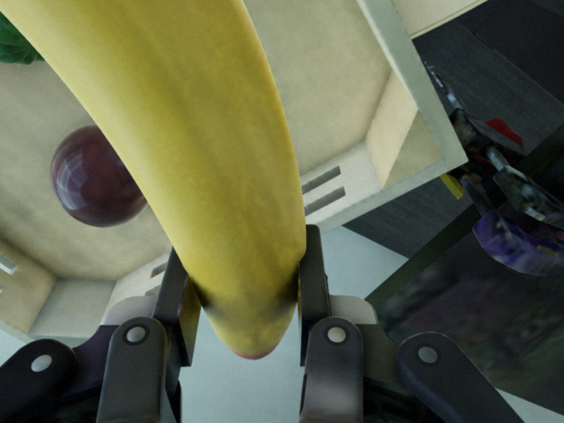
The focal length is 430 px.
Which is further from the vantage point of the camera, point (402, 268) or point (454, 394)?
point (402, 268)

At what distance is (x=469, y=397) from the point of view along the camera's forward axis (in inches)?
3.25

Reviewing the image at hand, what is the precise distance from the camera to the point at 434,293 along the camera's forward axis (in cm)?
38.5

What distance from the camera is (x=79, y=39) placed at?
67 mm

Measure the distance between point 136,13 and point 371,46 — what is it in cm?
16.6

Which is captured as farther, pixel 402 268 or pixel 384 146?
pixel 402 268

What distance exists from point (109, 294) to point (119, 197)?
124 millimetres

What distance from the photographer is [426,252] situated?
37.2 centimetres

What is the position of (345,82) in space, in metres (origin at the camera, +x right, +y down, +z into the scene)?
(0.033, -0.067, 0.220)

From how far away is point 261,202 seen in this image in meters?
0.093

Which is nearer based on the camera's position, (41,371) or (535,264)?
(41,371)

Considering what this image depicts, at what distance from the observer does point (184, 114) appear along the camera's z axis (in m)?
0.075

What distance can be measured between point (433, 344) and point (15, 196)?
0.861 ft

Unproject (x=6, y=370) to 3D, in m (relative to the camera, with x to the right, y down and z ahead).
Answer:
(-0.056, 0.032, 0.086)

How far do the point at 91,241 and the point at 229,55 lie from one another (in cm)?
24.4

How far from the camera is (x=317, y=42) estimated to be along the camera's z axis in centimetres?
20.8

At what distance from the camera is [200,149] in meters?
0.080
